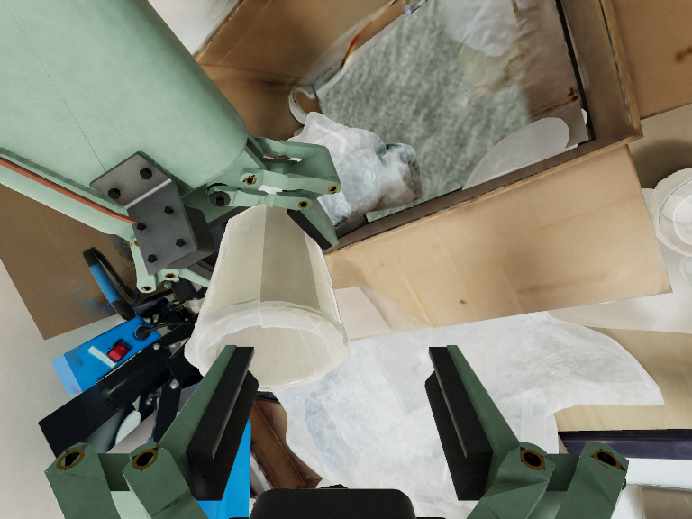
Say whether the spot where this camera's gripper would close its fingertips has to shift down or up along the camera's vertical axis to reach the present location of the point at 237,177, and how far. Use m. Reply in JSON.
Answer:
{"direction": "up", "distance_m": 0.084}

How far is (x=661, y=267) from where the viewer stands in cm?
25.9

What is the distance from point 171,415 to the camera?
0.62 metres

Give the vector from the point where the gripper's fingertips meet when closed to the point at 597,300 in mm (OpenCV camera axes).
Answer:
(215, -7, 131)

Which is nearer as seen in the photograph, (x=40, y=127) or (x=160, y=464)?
(x=160, y=464)

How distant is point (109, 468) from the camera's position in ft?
0.30

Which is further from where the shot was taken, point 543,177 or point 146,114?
point 543,177

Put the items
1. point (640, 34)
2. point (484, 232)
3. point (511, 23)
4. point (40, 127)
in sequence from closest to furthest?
point (40, 127)
point (640, 34)
point (484, 232)
point (511, 23)

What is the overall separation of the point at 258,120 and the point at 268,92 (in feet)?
0.21

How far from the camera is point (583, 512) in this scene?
7.8cm

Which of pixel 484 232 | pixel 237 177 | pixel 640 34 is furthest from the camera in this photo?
pixel 484 232

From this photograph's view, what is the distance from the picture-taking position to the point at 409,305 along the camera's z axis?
381 mm

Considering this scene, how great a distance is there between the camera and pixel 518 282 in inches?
12.40

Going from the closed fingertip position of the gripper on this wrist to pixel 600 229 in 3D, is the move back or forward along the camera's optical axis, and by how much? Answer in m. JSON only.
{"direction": "forward", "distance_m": 0.106}

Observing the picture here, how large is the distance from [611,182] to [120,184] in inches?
12.12

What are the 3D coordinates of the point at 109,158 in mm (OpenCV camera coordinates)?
(-97, -42, 141)

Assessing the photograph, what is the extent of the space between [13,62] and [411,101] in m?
0.50

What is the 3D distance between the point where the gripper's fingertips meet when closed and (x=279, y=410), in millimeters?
583

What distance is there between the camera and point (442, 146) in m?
0.52

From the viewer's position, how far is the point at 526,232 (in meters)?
0.29

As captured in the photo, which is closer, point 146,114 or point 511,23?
point 146,114

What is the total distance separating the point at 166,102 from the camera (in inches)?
5.12

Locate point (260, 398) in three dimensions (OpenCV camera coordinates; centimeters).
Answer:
(-17.4, 28.5, 70.3)

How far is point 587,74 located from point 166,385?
0.77 metres

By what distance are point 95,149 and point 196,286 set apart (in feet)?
2.10

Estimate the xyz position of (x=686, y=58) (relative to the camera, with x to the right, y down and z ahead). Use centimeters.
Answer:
(21.1, -12.5, 21.3)

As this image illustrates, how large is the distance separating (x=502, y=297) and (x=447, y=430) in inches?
9.28
